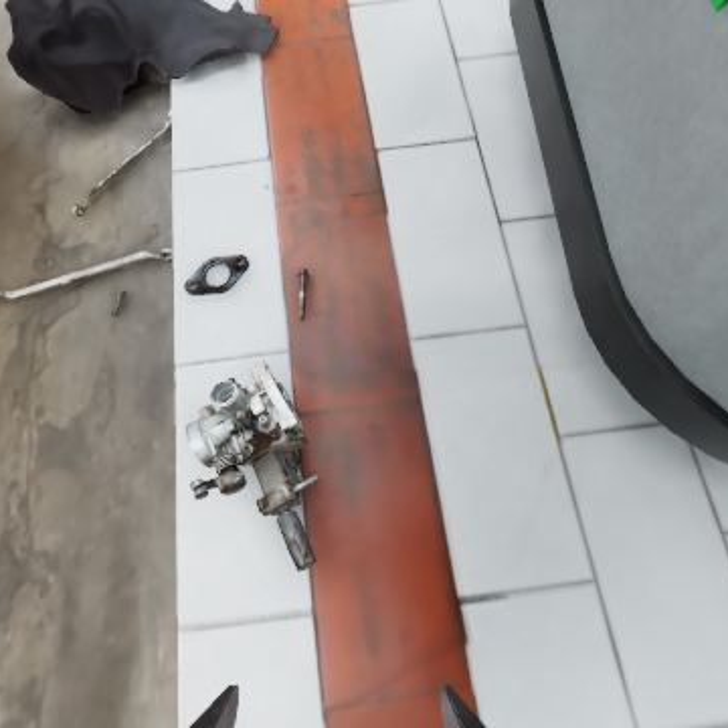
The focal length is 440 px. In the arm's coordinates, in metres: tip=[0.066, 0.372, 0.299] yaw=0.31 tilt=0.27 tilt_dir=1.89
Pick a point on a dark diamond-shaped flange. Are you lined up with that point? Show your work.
Dark diamond-shaped flange: pixel (197, 278)
Where the gripper would land: (346, 568)
Gap right in the image ≈ -0.137 m
Gap up in the image ≈ 0.244 m
Image right, in the arm's axes = (cos(yaw), sin(yaw)) = (cos(0.31), sin(0.31)) = (0.952, 0.305)
Image up, in the arm's axes = (-sin(yaw), cos(yaw)) = (-0.305, 0.952)
Move = gap right × image right + gap up × image up = -0.137 × (0.952, 0.305) + 0.244 × (-0.305, 0.952) = (-0.205, 0.191) m
Target = tip + move = (0.066, 0.372) + (-0.205, 0.191) = (-0.139, 0.563) m
Distance to move = √((-0.205)² + 0.191²) = 0.280 m
Lined up (within 0.02 m)? 0.280 ≥ 0.02, so no
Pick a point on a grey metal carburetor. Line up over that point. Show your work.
Grey metal carburetor: pixel (267, 417)
Where the gripper would land: (346, 568)
Gap right in the image ≈ -0.053 m
Gap up in the image ≈ 0.103 m
Image right, in the arm's axes = (cos(yaw), sin(yaw)) = (cos(0.31), sin(0.31)) = (0.952, 0.305)
Image up, in the arm's axes = (-sin(yaw), cos(yaw)) = (-0.305, 0.952)
Move = gap right × image right + gap up × image up = -0.053 × (0.952, 0.305) + 0.103 × (-0.305, 0.952) = (-0.082, 0.082) m
Target = tip + move = (0.066, 0.372) + (-0.082, 0.082) = (-0.016, 0.454) m
Distance to move = √((-0.082)² + 0.082²) = 0.116 m
Lined up to begin with (within 0.02 m)? 0.116 ≥ 0.02, so no
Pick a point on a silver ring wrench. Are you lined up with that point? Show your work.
Silver ring wrench: pixel (150, 257)
Where the gripper would land: (346, 568)
Gap right in the image ≈ -0.201 m
Gap up in the image ≈ 0.287 m
Image right, in the arm's axes = (cos(yaw), sin(yaw)) = (cos(0.31), sin(0.31)) = (0.952, 0.305)
Image up, in the arm's axes = (-sin(yaw), cos(yaw)) = (-0.305, 0.952)
Move = gap right × image right + gap up × image up = -0.201 × (0.952, 0.305) + 0.287 × (-0.305, 0.952) = (-0.279, 0.212) m
Target = tip + move = (0.066, 0.372) + (-0.279, 0.212) = (-0.213, 0.584) m
Distance to move = √((-0.279)² + 0.212²) = 0.350 m
Lined up (within 0.02 m)? 0.350 ≥ 0.02, so no
